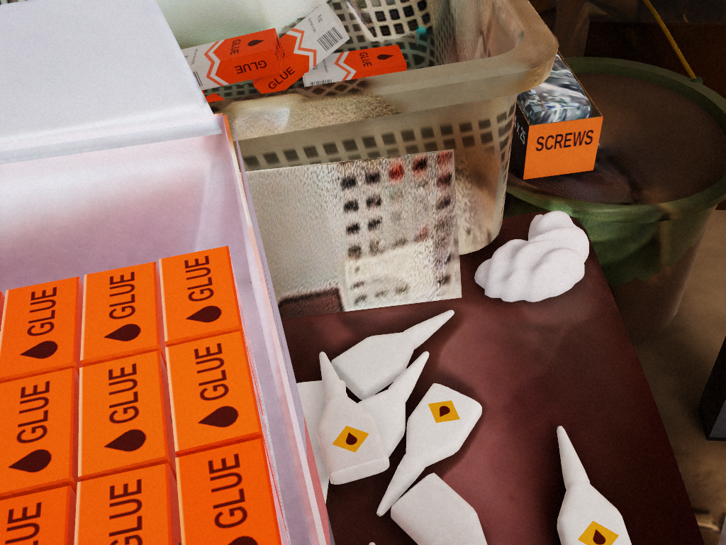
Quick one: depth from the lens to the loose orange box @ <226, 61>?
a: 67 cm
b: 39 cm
a
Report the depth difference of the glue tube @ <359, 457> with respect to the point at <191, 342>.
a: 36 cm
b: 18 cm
b
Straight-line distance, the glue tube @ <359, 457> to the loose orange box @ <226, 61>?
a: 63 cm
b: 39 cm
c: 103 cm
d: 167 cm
b
